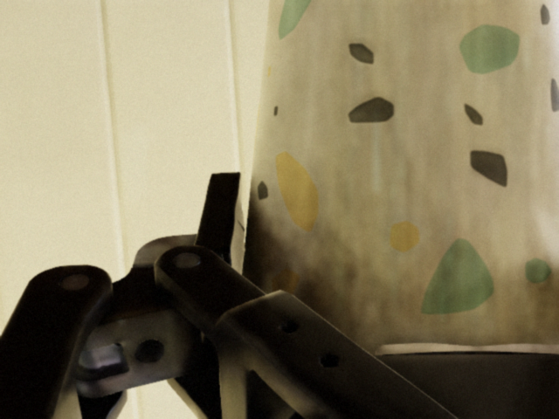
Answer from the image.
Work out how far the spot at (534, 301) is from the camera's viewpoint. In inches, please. 4.8 in
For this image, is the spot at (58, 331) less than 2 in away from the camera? no
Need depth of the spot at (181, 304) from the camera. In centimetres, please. 10.7 cm
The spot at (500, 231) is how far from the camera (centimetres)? 12.0 cm
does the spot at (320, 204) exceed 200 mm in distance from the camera no
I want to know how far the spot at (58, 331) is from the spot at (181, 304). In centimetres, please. 1.9 cm
